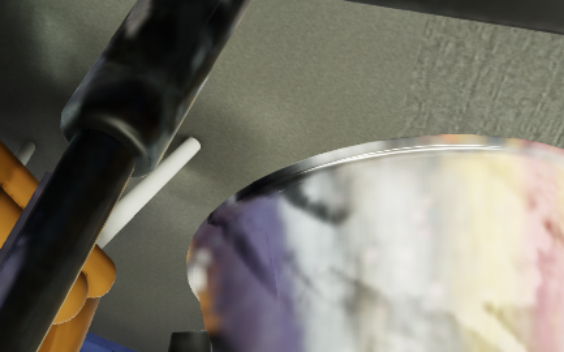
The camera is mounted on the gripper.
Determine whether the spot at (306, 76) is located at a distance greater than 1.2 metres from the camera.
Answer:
yep
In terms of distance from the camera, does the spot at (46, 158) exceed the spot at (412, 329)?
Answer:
yep
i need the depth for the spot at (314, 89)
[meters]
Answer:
1.46
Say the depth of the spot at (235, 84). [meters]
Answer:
1.52
